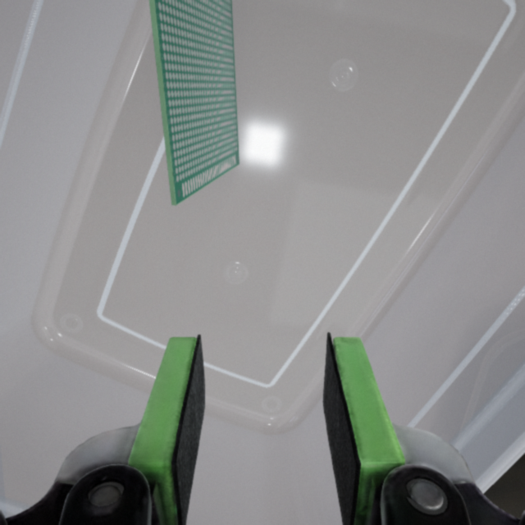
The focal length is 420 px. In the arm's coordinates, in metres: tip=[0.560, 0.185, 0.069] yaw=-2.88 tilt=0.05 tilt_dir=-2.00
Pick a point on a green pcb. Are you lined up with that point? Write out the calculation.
Green pcb: at (182, 84)
Going straight down, the gripper lands at: (255, 225)
Gap right in the image ≈ -0.024 m
Gap up in the image ≈ 0.068 m
Image right, in the arm's axes = (cos(yaw), sin(yaw)) = (cos(-2.88), sin(-2.88)) = (-0.966, -0.259)
Image up, in the arm's axes = (-sin(yaw), cos(yaw)) = (0.259, -0.966)
Move = gap right × image right + gap up × image up = -0.024 × (-0.966, -0.259) + 0.068 × (0.259, -0.966) = (0.041, -0.059) m
Target = tip + move = (0.560, 0.185) + (0.041, -0.059) = (0.601, 0.126) m
Distance to move = √(0.041² + (-0.059)²) = 0.072 m
Lined up (within 0.02 m)? 0.072 ≥ 0.02, so no
